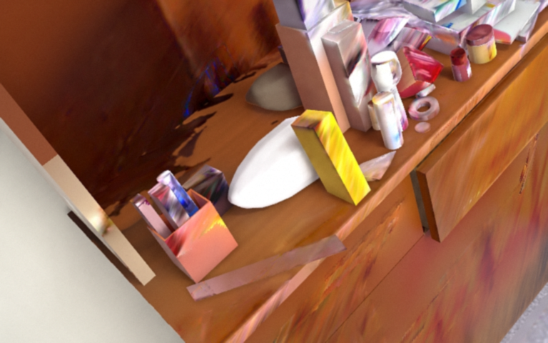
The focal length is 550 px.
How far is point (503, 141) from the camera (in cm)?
93.6
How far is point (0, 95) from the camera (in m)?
0.582
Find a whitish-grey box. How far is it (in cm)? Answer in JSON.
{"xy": [349, 58], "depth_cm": 79.3}
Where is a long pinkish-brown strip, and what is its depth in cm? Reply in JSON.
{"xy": [246, 277], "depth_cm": 74.6}
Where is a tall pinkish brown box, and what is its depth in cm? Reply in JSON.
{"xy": [316, 77], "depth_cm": 83.4}
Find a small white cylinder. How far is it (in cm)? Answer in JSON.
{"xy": [387, 111], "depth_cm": 77.8}
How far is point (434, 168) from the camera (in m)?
0.819
